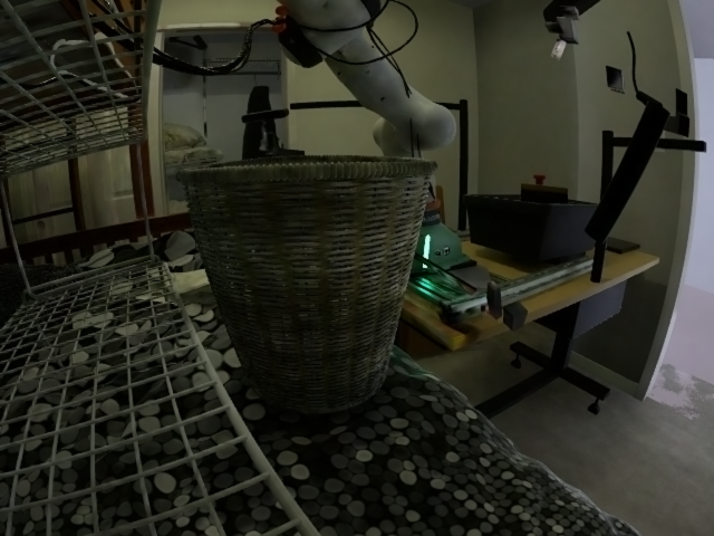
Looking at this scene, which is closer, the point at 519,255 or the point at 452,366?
the point at 519,255

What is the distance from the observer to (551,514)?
23.1 cm

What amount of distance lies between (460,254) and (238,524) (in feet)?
2.592

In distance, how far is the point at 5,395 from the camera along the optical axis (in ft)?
1.111

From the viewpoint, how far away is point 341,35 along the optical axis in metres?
0.540

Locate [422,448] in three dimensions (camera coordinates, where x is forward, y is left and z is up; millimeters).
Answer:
(329, -69, -190)

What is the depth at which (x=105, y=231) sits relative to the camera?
1.110 metres

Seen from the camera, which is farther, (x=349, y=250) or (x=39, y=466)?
(x=349, y=250)

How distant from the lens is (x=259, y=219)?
0.873 ft

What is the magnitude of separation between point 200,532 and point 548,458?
52.80 inches

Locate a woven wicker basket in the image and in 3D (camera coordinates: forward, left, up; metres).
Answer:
(319, 202), at (0.262, 0.029, 0.050)

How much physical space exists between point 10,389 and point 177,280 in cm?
46.2

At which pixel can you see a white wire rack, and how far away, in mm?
(264, 472), 122 mm

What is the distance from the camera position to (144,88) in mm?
196

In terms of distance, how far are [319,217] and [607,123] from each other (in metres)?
1.709

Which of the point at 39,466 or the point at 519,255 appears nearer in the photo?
the point at 39,466

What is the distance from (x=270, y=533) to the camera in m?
0.094

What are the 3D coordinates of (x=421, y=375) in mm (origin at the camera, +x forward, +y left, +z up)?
(493, -95, -160)

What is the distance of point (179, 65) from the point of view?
282 mm
